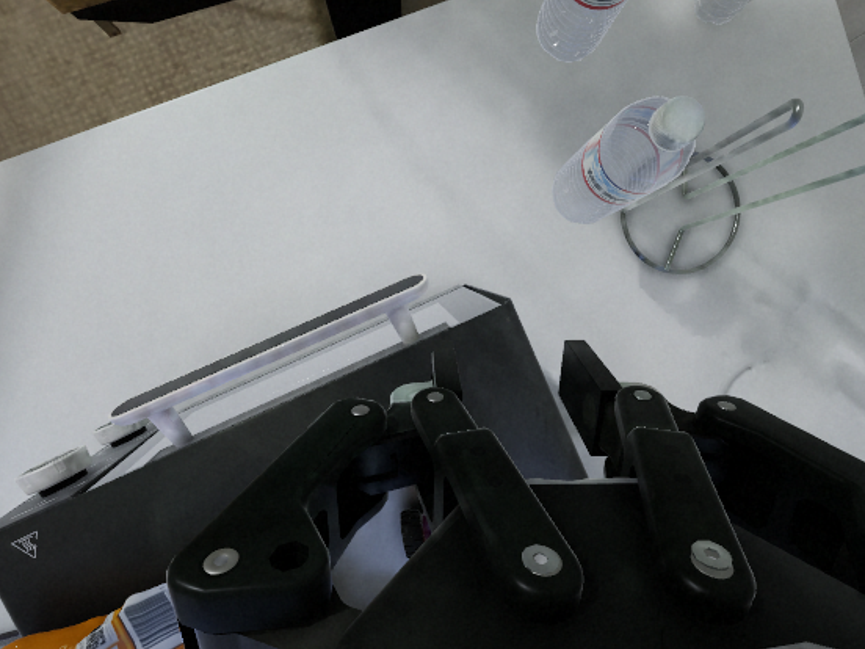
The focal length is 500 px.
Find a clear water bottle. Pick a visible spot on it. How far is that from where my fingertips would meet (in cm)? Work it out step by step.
Where the fingertips would meet: pixel (505, 364), depth ≈ 17.2 cm
Clear water bottle: pixel (611, 173), depth ≈ 36.2 cm
Forward = object depth - fingertip depth = 36.2 - 17.2 = 19.0 cm
Right of the fingertips ≈ 10.3 cm
Down from the fingertips ≈ -13.2 cm
Straight-line distance = √(forward² + right² + down²) = √(19.0² + 10.3² + (-13.2)²) = 25.3 cm
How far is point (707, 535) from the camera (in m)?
0.077
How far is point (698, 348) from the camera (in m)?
0.520
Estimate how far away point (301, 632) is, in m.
0.075
